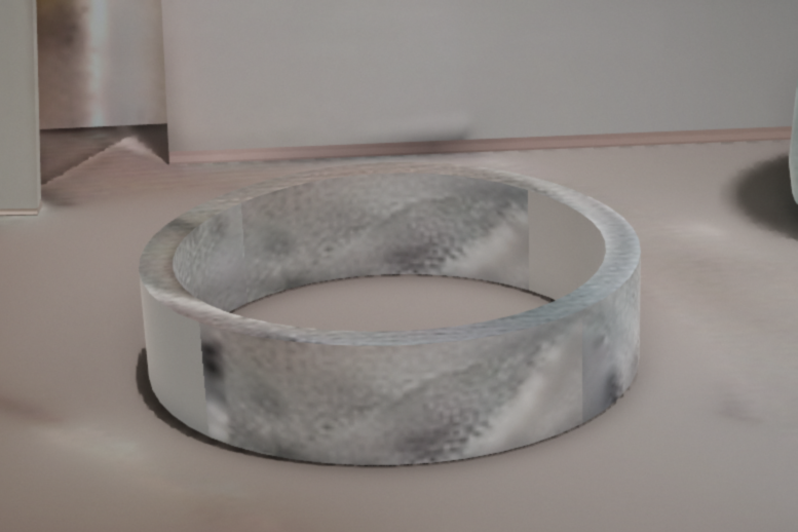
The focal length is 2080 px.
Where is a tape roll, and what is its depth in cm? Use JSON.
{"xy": [190, 260], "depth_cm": 38.4}
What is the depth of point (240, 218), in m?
0.397
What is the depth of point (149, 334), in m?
0.364
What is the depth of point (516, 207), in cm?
39.7
